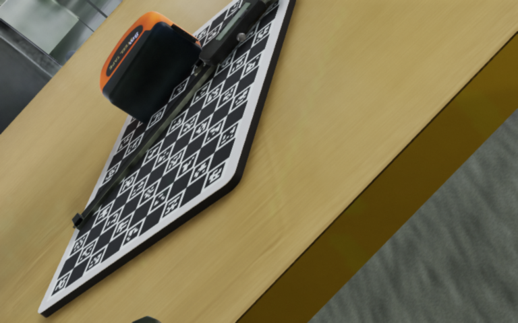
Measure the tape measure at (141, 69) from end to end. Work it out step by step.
Real span: about 8.0 cm
Edges: (113, 104), (178, 25)
Span in the image = sqrt((178 - 113)^2 + (104 - 25)^2) = 102 px
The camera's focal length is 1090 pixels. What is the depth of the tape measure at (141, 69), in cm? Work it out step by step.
Depth = focal length * real span / span in the image = 1090 * 8.0 / 102 = 85.5 cm
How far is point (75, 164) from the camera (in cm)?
97.9
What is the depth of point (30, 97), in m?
1.444
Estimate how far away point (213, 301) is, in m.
0.559
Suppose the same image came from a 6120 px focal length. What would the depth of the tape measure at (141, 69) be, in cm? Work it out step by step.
Depth = focal length * real span / span in the image = 6120 * 8.0 / 102 = 480.0 cm
